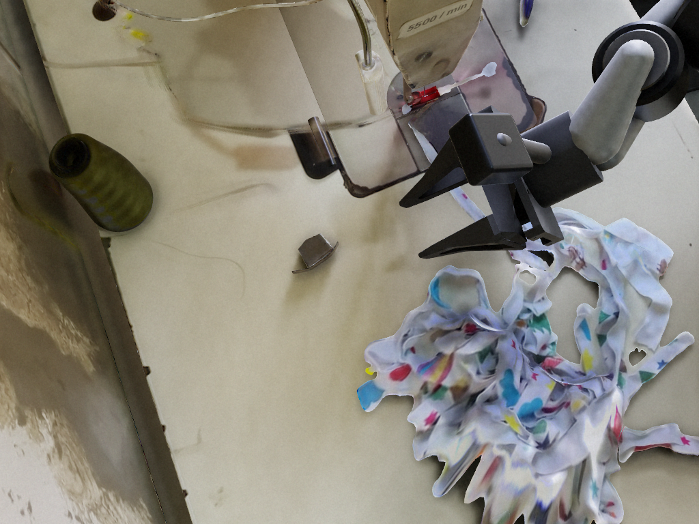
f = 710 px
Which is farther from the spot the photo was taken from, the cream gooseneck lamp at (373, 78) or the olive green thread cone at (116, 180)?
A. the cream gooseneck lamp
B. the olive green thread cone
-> B
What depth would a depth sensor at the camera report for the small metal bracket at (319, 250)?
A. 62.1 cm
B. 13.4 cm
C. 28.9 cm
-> A
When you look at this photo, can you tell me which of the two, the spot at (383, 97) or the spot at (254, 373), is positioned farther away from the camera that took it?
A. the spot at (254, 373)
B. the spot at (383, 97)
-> A
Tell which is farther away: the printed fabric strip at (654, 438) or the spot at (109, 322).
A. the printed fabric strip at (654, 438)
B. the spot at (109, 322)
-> B
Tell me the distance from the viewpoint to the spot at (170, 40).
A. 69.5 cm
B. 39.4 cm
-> A
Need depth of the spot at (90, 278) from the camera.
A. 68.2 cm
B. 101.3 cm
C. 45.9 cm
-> A
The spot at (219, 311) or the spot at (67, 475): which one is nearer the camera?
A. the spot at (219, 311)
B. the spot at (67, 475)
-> B
